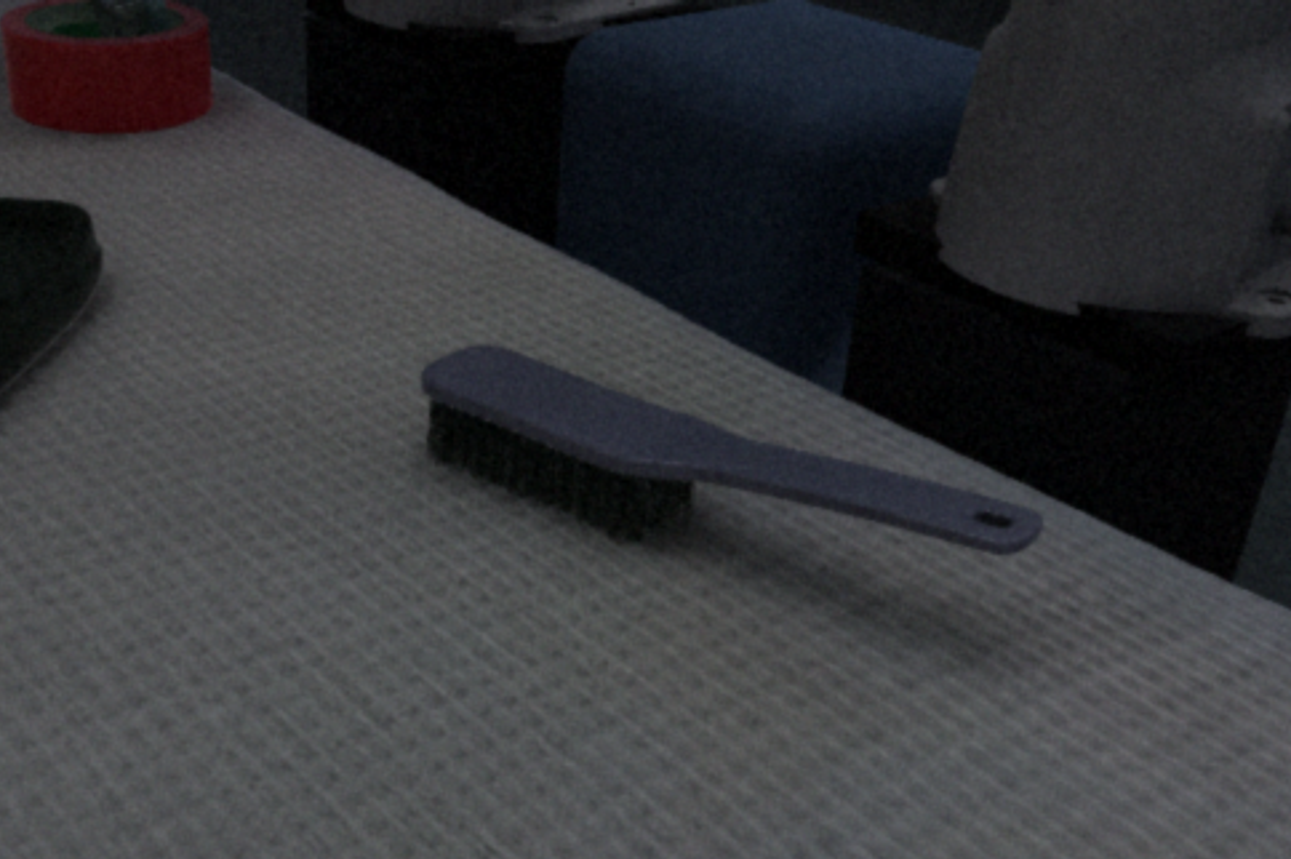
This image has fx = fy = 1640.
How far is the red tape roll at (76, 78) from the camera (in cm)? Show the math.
True size ≈ 10.1 cm
Opposite edges: (5, 66), (210, 66)
Size in the image = 210 - 5 = 205 px
Distance = focal length · true size / size in the image = 1640 · 10.1 / 205 = 80.8 cm
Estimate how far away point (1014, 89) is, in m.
0.659
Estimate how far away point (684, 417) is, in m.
0.515
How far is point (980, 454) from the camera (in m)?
0.708
